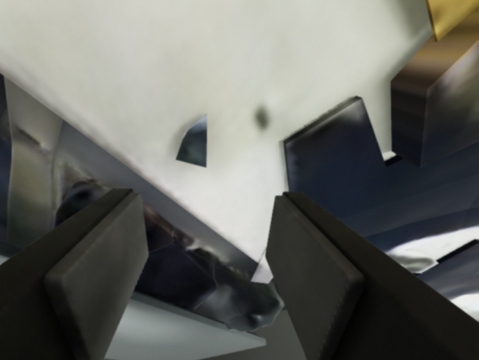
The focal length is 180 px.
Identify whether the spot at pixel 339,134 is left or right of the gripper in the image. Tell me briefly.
Right, I think.
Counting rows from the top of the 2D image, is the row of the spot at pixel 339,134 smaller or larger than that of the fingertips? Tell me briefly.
The row number is smaller for the spot at pixel 339,134.
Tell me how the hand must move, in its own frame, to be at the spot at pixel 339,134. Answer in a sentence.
Shift 0.072 meters right, 0.029 meters up and 0.045 meters forward.
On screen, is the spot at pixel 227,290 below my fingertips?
Yes.
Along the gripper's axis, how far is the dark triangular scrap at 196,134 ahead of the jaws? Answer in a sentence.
It's 0.045 meters.
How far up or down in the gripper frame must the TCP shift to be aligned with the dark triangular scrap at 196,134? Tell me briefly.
About 0.029 meters up.
